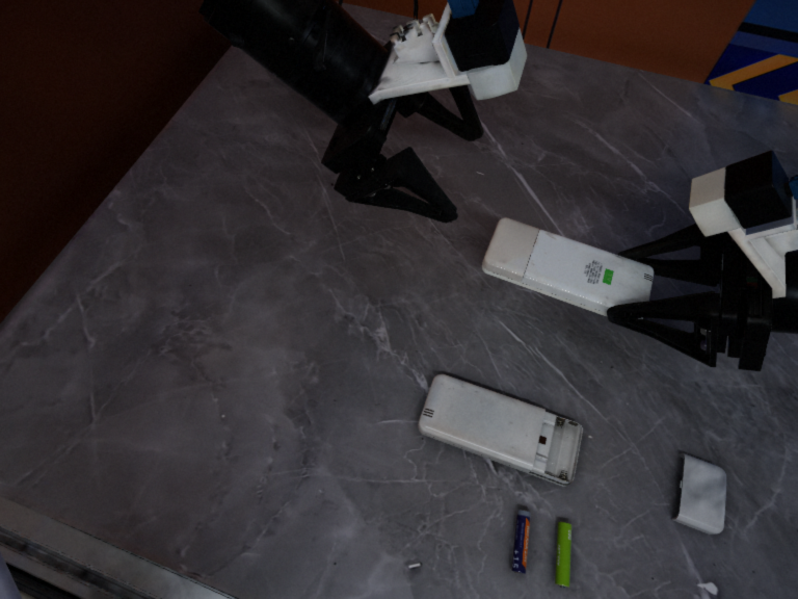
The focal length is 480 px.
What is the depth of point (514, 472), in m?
0.387
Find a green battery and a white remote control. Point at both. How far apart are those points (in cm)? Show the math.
Green battery: at (563, 550), depth ≈ 35.1 cm
White remote control: at (553, 451), depth ≈ 38.9 cm
Difference in the image plane ≈ 6.1 cm
Depth difference = 38.9 - 35.1 = 3.8 cm
Total distance = sqrt(difference in the image plane^2 + depth difference^2) = sqrt(6.1^2 + 3.8^2) = 7.2 cm
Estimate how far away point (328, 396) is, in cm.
41.6
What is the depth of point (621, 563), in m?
0.357
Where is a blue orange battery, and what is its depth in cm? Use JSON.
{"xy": [523, 547], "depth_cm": 35.2}
